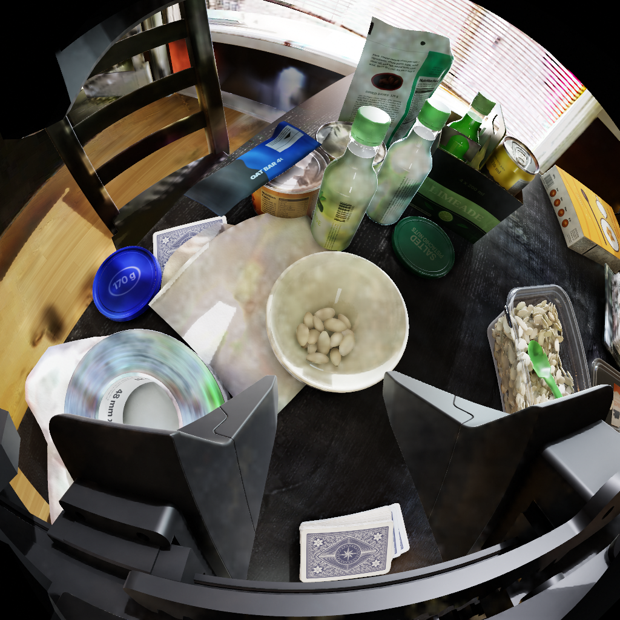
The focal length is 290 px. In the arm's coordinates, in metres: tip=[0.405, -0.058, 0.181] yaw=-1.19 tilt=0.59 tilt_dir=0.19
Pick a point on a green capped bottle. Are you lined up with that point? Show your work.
Green capped bottle: at (341, 179)
Spot straight below the gripper: (294, 398)
Error right in the image ≈ 0.029 m
Error up in the image ≈ 0.161 m
Image right, in the arm's axes = (cos(yaw), sin(yaw)) = (cos(-1.19), sin(-1.19)) = (0.372, -0.928)
Image up, in the arm's axes = (-sin(yaw), cos(yaw)) = (0.928, 0.372)
Move = error right × image right + error up × image up = 0.029 × (0.372, -0.928) + 0.161 × (0.928, 0.372) = (0.160, 0.033) m
New position = tip + move = (0.405, -0.058) + (0.160, 0.033) = (0.565, -0.025) m
Distance to move = √(0.160² + 0.033²) = 0.163 m
Lined up (within 0.02 m)? 0.163 ≥ 0.02, so no
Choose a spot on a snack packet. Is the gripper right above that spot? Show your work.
Snack packet: at (273, 154)
Spot straight below the gripper: (294, 398)
Error right in the image ≈ -0.026 m
Error up in the image ≈ 0.226 m
Image right, in the arm's axes = (cos(yaw), sin(yaw)) = (cos(-1.19), sin(-1.19)) = (0.372, -0.928)
Image up, in the arm's axes = (-sin(yaw), cos(yaw)) = (0.928, 0.372)
Move = error right × image right + error up × image up = -0.026 × (0.372, -0.928) + 0.226 × (0.928, 0.372) = (0.200, 0.108) m
New position = tip + move = (0.405, -0.058) + (0.200, 0.108) = (0.605, 0.050) m
Distance to move = √(0.200² + 0.108²) = 0.227 m
Lined up (within 0.02 m)? 0.227 ≥ 0.02, so no
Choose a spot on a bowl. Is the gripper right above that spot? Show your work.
Bowl: at (376, 297)
Spot straight below the gripper: (294, 398)
Error right in the image ≈ 0.072 m
Error up in the image ≈ 0.085 m
Image right, in the arm's axes = (cos(yaw), sin(yaw)) = (cos(-1.19), sin(-1.19)) = (0.372, -0.928)
Image up, in the arm's axes = (-sin(yaw), cos(yaw)) = (0.928, 0.372)
Move = error right × image right + error up × image up = 0.072 × (0.372, -0.928) + 0.085 × (0.928, 0.372) = (0.106, -0.035) m
New position = tip + move = (0.405, -0.058) + (0.106, -0.035) = (0.511, -0.093) m
Distance to move = √(0.106² + (-0.035)²) = 0.112 m
Lined up (within 0.02 m)? 0.112 ≥ 0.02, so no
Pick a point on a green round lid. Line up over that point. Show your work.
Green round lid: at (437, 259)
Spot straight below the gripper: (294, 398)
Error right in the image ≈ 0.174 m
Error up in the image ≈ 0.151 m
Image right, in the arm's axes = (cos(yaw), sin(yaw)) = (cos(-1.19), sin(-1.19)) = (0.372, -0.928)
Image up, in the arm's axes = (-sin(yaw), cos(yaw)) = (0.928, 0.372)
Move = error right × image right + error up × image up = 0.174 × (0.372, -0.928) + 0.151 × (0.928, 0.372) = (0.205, -0.105) m
New position = tip + move = (0.405, -0.058) + (0.205, -0.105) = (0.610, -0.163) m
Distance to move = √(0.205² + (-0.105)²) = 0.230 m
Lined up before the move (within 0.02 m)? 0.230 ≥ 0.02, so no
